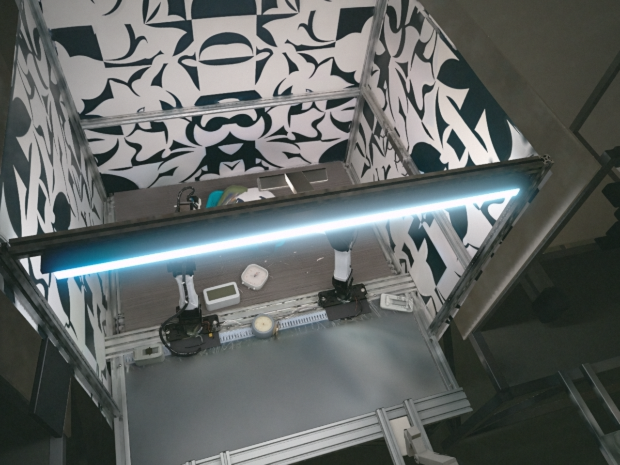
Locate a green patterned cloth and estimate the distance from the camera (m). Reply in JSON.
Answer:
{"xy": [224, 199], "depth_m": 2.143}

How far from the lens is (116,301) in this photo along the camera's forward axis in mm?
1974

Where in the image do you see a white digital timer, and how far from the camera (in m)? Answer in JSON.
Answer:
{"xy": [220, 291], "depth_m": 1.929}

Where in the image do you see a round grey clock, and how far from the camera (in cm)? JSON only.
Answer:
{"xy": [261, 327], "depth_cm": 186.5}

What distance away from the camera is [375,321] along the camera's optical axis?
1.972 metres

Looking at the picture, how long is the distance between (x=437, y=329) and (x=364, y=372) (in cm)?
34.3

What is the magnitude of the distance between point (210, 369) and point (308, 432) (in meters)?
0.415

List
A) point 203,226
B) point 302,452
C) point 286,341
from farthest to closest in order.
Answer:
1. point 286,341
2. point 302,452
3. point 203,226

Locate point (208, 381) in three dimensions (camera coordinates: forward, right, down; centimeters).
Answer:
(176.4, -36.4, 53.4)

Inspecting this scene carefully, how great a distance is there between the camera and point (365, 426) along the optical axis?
172.7 cm

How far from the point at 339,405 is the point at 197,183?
1.214m

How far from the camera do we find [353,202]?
3.549 ft

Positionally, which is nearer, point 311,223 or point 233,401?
point 311,223

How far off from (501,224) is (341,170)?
1.189 meters

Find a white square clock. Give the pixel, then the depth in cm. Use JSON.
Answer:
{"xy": [256, 273], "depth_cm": 201.0}

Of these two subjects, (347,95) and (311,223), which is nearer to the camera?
(311,223)

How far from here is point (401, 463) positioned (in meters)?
1.628

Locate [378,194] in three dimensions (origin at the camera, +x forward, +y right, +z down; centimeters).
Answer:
(109.7, 15.3, -8.4)

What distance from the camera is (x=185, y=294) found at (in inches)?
66.16

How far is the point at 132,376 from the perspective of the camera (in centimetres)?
175.0

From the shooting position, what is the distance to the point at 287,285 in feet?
6.691
